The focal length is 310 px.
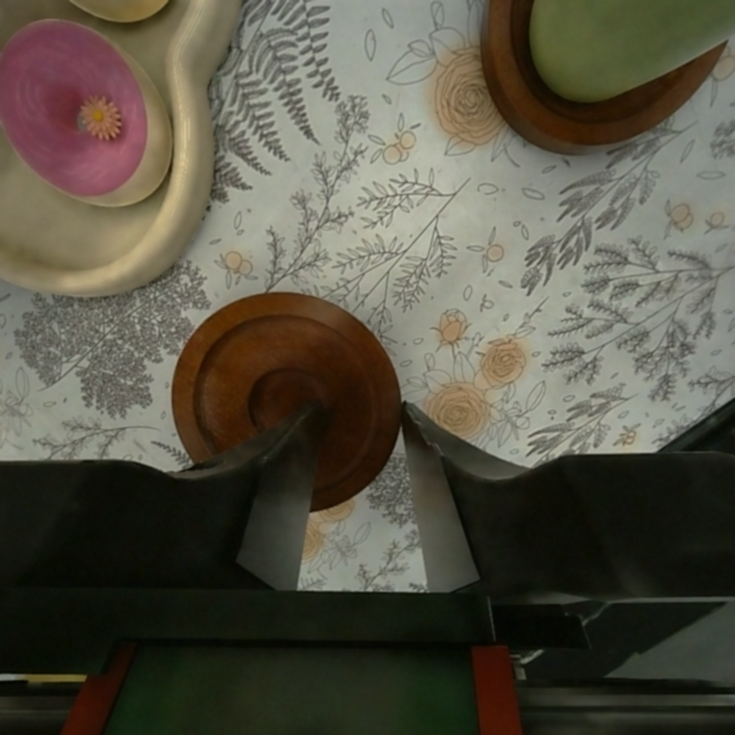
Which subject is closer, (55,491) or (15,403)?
(55,491)

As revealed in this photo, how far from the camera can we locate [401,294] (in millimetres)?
183

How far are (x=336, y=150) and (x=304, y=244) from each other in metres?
0.05

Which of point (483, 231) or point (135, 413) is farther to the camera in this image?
point (135, 413)

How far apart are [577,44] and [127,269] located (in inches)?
8.72

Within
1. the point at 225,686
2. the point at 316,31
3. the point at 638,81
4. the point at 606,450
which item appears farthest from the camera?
the point at 606,450

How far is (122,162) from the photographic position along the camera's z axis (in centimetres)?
14.1

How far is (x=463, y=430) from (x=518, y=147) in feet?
0.53

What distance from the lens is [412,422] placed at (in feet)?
0.39

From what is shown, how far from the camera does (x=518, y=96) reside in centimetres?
14.8

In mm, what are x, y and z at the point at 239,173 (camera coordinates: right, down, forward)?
(-70, -106, 170)

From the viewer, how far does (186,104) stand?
0.15 metres

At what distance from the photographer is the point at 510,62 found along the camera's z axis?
0.14 m

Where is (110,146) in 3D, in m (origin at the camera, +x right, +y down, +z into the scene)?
(-0.113, -0.097, 0.137)

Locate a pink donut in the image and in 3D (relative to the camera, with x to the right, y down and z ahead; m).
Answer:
(76,130), at (-0.137, -0.111, 0.146)

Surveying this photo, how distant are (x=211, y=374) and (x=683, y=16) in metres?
0.21

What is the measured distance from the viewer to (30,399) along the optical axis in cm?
20.5

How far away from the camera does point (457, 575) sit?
0.238ft
